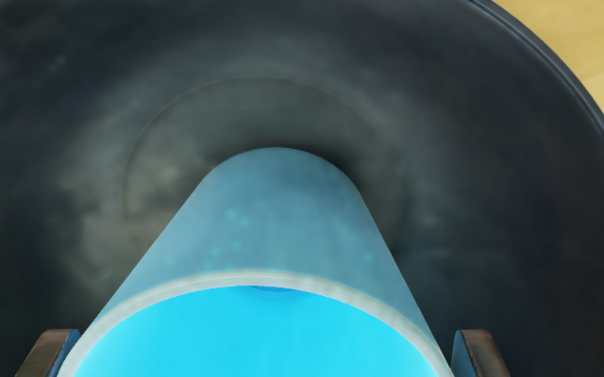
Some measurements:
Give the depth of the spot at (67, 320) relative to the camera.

roughly 18.3 cm

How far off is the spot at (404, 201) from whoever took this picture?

roughly 18.4 cm

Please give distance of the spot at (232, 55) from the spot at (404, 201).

roughly 6.8 cm

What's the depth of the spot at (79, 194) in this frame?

roughly 17.6 cm

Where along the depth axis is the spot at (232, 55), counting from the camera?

roughly 16.1 cm

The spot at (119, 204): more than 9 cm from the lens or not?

yes

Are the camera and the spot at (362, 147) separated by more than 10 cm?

yes

